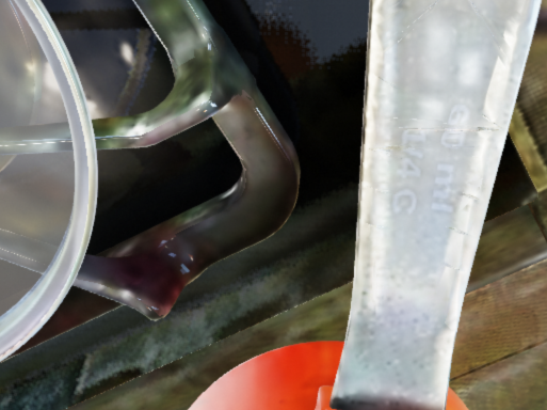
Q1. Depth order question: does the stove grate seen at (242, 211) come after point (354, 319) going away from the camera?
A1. Yes.

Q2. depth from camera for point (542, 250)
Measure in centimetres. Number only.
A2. 35

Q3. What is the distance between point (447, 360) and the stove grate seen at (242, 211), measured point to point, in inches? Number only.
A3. 8

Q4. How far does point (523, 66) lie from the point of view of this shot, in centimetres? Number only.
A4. 9

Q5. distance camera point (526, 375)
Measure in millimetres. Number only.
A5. 316

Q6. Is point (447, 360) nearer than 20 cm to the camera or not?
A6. Yes.

